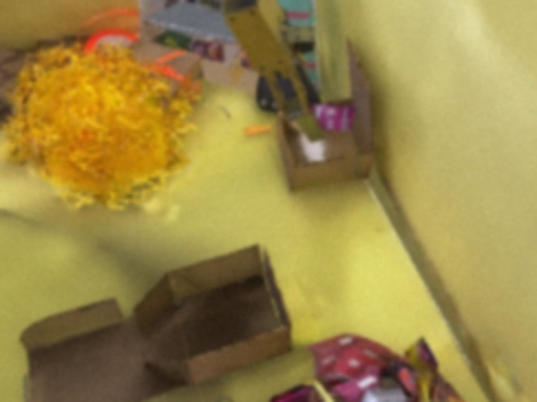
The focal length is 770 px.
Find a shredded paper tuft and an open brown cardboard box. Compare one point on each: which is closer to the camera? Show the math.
Shredded paper tuft: pixel (120, 78), depth ~ 105.0 cm
Open brown cardboard box: pixel (193, 343), depth ~ 84.4 cm
Compare the depths: 84.4 < 105.0
Closer: open brown cardboard box
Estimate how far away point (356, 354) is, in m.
0.79
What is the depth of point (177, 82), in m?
1.07
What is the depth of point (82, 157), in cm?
98.9
